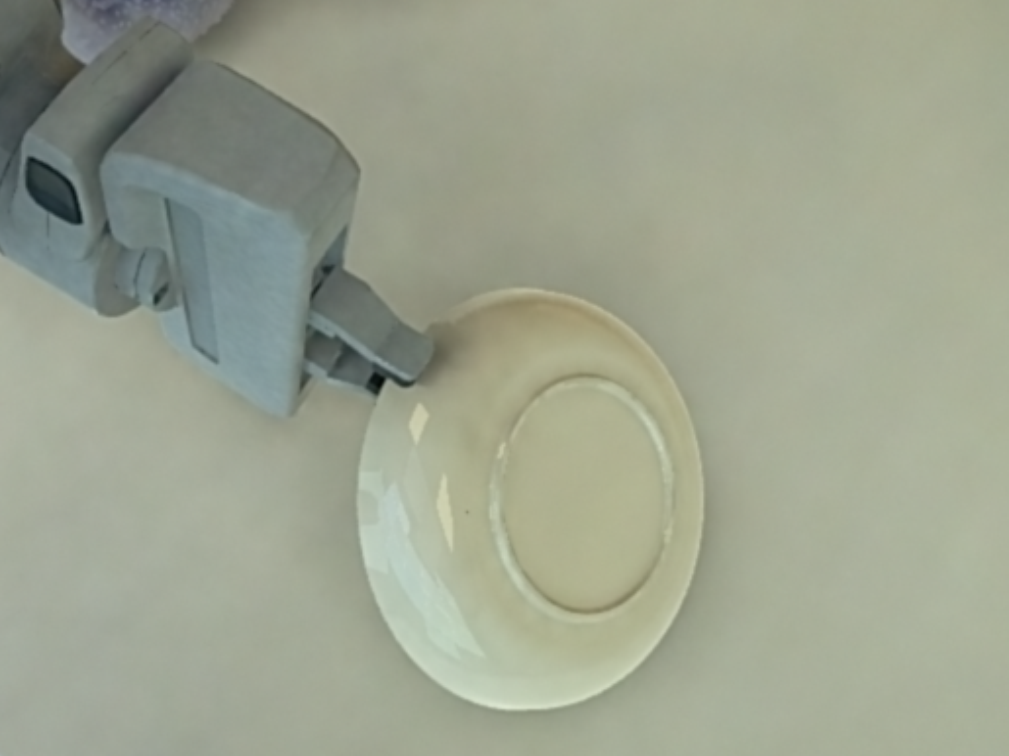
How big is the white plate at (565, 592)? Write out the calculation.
True size ≈ 16.8 cm
Edge pixels: (529, 290), (529, 708)
Apparent size = 708 − 290 = 418 px
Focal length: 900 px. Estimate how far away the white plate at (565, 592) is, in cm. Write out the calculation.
Depth = focal length × true size ÷ apparent size = 900 × 16.8 ÷ 418 = 36.2 cm
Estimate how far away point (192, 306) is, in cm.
38.3
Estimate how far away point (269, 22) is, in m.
0.60
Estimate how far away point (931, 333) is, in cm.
50.0
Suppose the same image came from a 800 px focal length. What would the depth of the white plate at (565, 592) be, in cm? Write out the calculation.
Depth = focal length × true size ÷ apparent size = 800 × 16.8 ÷ 418 = 32.2 cm
